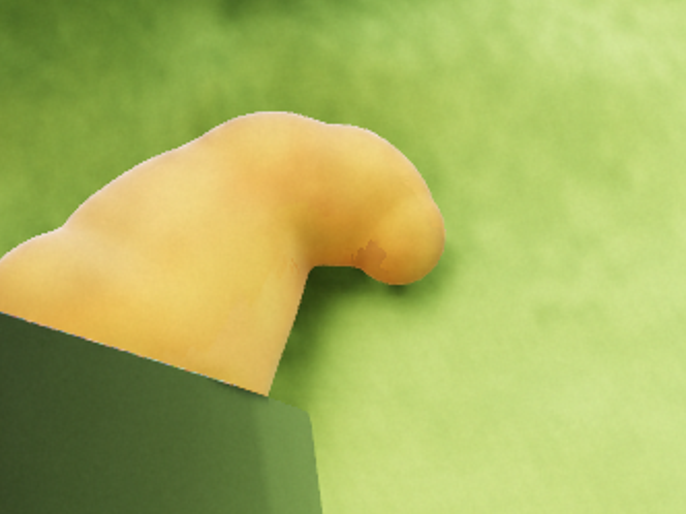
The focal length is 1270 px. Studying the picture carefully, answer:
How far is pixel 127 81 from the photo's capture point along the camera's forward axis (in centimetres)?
17.3

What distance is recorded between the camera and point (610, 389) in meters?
0.155

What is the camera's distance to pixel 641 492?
0.150 meters

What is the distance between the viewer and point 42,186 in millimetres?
170

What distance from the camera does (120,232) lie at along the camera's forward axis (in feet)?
0.450

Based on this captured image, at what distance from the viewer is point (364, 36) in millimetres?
171

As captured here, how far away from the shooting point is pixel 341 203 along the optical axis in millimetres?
149

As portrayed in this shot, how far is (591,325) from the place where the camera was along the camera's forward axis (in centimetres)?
15.8
